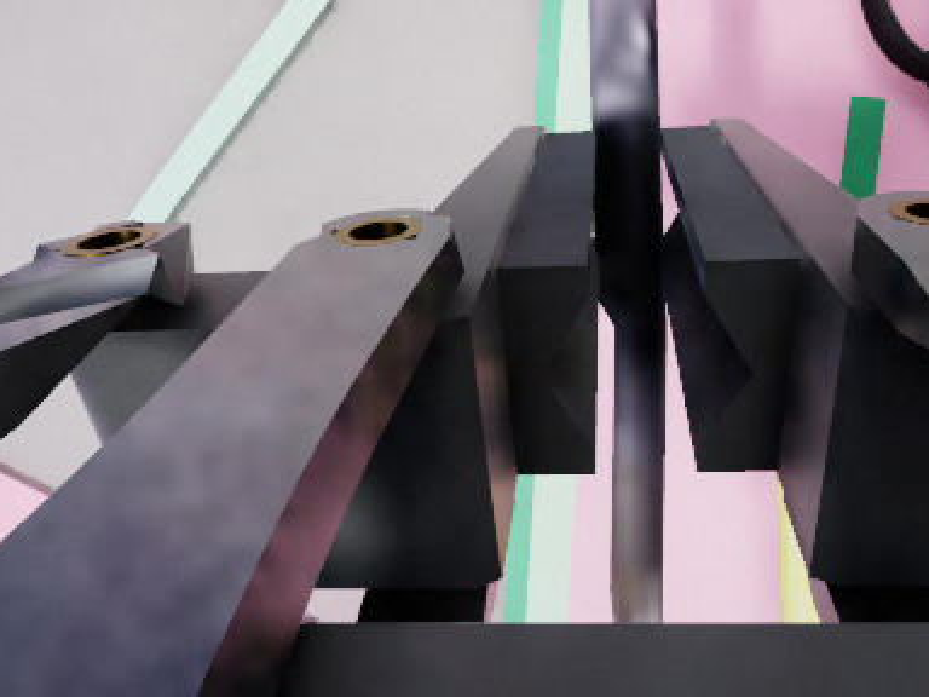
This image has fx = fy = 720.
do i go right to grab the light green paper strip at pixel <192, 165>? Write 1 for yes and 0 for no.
0
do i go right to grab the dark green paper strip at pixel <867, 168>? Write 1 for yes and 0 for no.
1
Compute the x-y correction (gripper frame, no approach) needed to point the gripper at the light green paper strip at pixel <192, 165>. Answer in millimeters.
The alignment correction needed for the light green paper strip at pixel <192, 165> in the gripper's frame is 115 mm left and 15 mm down.
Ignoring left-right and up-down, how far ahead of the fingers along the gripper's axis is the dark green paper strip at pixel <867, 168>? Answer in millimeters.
Still 76 mm.
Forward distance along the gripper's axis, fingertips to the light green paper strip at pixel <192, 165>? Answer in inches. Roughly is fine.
The light green paper strip at pixel <192, 165> is 3 in ahead.
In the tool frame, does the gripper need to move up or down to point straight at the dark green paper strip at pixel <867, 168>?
In the gripper's frame, pointing straight at the dark green paper strip at pixel <867, 168> requires the gripper to move down.
